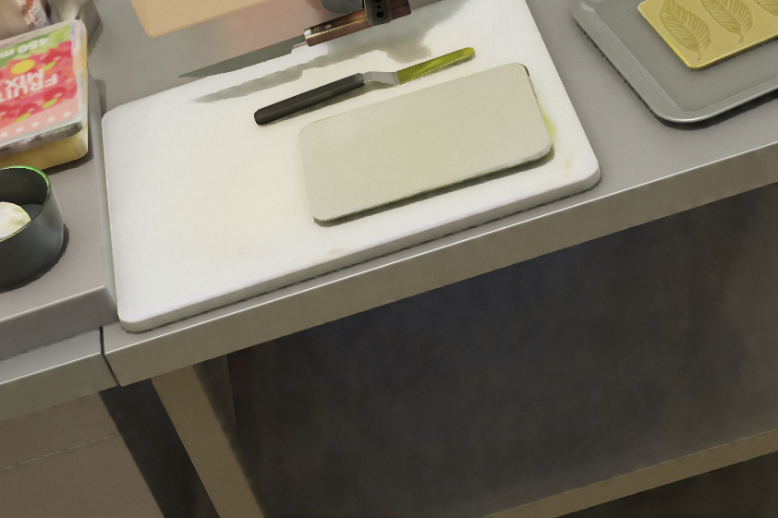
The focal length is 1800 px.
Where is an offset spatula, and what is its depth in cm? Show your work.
Pixel: (277, 112)
Edge pixels: (254, 115), (473, 50)
Apparent size = sqrt((473 - 254)**2 + (115 - 50)**2) = 228 px
Physical size ~ 20.1 cm
Distance from the camera = focal length * physical size / apparent size = 1800 * 20.1 / 228 = 158.7 cm
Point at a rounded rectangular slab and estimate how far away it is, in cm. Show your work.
Pixel: (455, 111)
Edge pixels: (304, 175), (539, 106)
Apparent size = sqrt((539 - 304)**2 + (175 - 106)**2) = 245 px
Physical size ~ 20.2 cm
Distance from the camera = focal length * physical size / apparent size = 1800 * 20.2 / 245 = 148.4 cm
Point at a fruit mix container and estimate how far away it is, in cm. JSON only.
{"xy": [45, 78], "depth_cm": 161.9}
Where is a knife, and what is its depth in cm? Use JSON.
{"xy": [359, 23], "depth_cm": 160.1}
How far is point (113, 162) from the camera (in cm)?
161.5
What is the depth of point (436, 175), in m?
1.453
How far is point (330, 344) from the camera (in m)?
1.898
